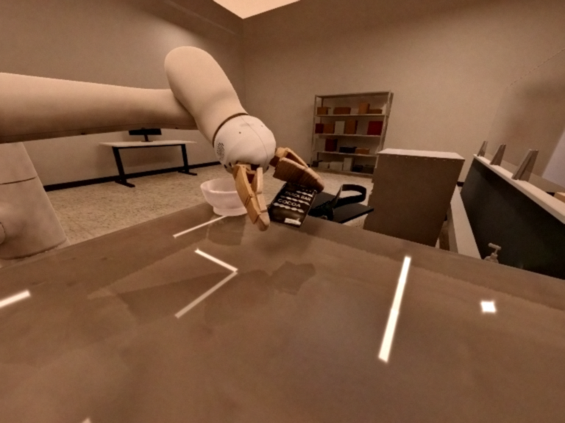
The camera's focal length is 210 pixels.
What distance separates the black wrapped snack bar at (295,196) from the camera? Tell me briefly. I'd estimate 325 millimetres.
The headset at (325,208) and the surface at (198,124): which of them is farther from the lens? Tell me briefly. The headset at (325,208), by depth.
How long would a straight line from the surface at (28,178) to the black wrapped snack bar at (295,196) be? Tell me briefly. Close to 791 millimetres.
Compared with the surface at (20,131), is the surface at (381,225) closer to the camera? Write 1 for yes and 0 for no. 0
